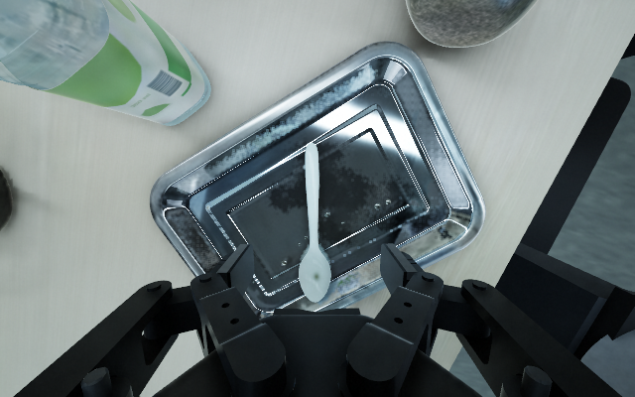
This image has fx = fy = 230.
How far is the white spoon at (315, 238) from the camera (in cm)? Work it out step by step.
True size ≈ 14.9 cm
Edges: (315, 144), (315, 302)
Apparent size = 302 − 144 = 158 px
Depth = focal length × true size / apparent size = 230 × 14.9 / 158 = 21.7 cm
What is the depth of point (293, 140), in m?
0.202
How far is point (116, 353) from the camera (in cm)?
6.6
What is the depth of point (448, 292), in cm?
9.7
